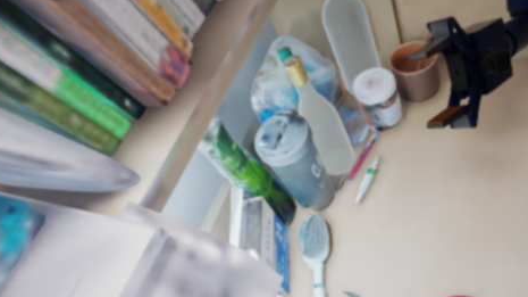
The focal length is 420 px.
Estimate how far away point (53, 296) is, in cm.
26.4
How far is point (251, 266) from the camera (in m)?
0.271
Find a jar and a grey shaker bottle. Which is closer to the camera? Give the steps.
Jar: at (383, 116), depth ≈ 83.2 cm
Grey shaker bottle: at (303, 188), depth ≈ 74.4 cm
Depths: 74.4 < 83.2
Closer to the camera: grey shaker bottle
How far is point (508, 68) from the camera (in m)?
0.507
